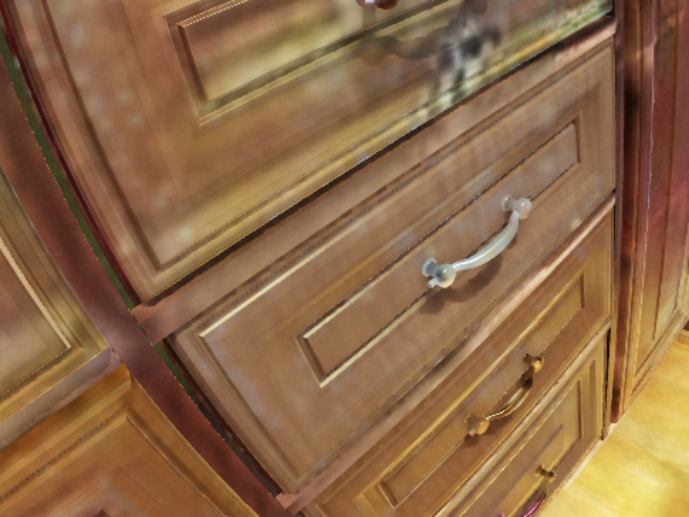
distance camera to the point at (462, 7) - 28 centimeters
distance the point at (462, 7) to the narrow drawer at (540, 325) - 29 centimeters
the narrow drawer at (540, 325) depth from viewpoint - 47 centimeters
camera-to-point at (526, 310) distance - 43 centimeters
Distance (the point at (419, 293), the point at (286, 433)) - 12 centimeters
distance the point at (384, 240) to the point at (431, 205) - 4 centimeters
